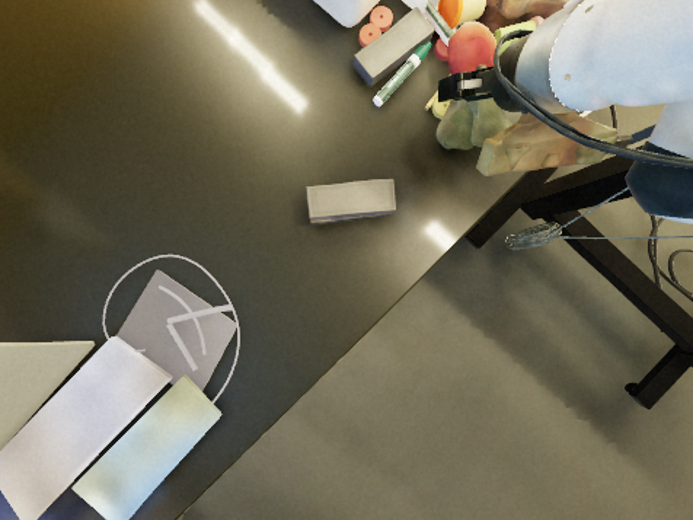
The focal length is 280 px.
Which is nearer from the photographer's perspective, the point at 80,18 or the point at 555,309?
the point at 80,18

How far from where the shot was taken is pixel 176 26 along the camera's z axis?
460 mm

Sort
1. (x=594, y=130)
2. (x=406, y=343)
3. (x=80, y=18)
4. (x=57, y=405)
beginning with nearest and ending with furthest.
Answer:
1. (x=594, y=130)
2. (x=57, y=405)
3. (x=80, y=18)
4. (x=406, y=343)

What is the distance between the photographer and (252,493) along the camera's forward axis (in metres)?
1.153

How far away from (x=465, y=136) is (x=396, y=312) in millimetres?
857

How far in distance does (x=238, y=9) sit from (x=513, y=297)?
131.3 centimetres

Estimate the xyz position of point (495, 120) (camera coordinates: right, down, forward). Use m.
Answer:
(0.222, -0.212, 0.440)

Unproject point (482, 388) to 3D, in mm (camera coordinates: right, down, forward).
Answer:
(565, 540, 1220)

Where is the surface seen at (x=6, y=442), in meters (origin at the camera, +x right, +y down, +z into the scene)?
(-0.566, 0.302, 0.422)

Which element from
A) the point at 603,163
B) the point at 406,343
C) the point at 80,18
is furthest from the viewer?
the point at 406,343

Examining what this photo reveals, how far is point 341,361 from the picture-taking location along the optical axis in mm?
1188

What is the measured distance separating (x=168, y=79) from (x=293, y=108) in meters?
0.221

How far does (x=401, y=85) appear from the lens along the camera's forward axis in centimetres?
48.0

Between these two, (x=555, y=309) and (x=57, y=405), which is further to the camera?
(x=555, y=309)

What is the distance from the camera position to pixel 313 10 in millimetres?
474

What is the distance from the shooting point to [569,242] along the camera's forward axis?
1.107 meters

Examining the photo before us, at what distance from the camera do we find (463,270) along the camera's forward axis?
4.025ft

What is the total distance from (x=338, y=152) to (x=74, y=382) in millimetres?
576

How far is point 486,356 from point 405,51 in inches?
46.27

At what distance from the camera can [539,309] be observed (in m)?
1.242

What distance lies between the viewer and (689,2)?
0.161 m

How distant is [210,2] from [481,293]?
1.251m

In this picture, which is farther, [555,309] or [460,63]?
[555,309]
